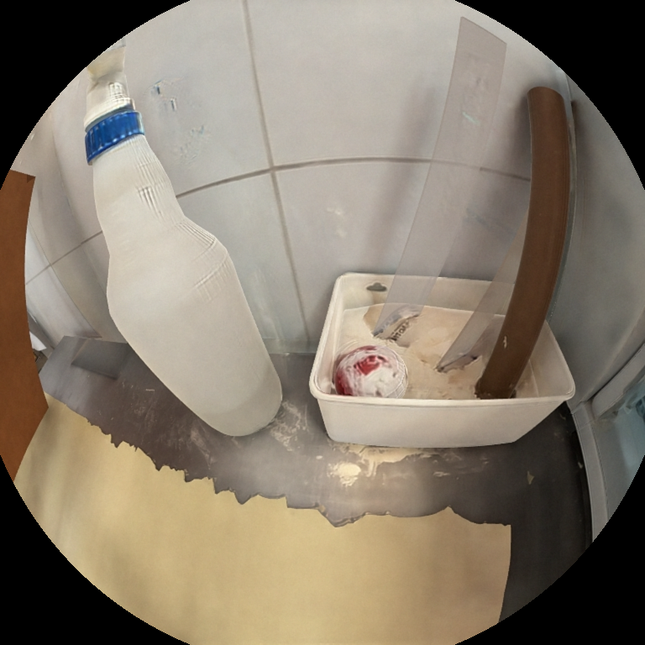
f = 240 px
Going straight from the clear ruler seen at column 456, row 348 to the long ruler seen at column 458, row 179 covers 4.7 inches.
Between the brown rolling pin seen at column 519, row 329 and the clear ruler seen at column 456, row 348, the one that comes first in depth is the brown rolling pin.
Between the point at column 220, row 317 and the white spray bottle seen at column 154, row 298, the nearer to the camera turns out to be the white spray bottle seen at column 154, row 298.
The camera's distance to the long ruler seen at column 458, row 179 comes out to 4.4 inches.
The straight-line distance between the point at column 459, row 317 and the point at column 386, row 515 is 6.7 inches.
The scene depth at the point at column 118, row 264 is 3.3 inches.
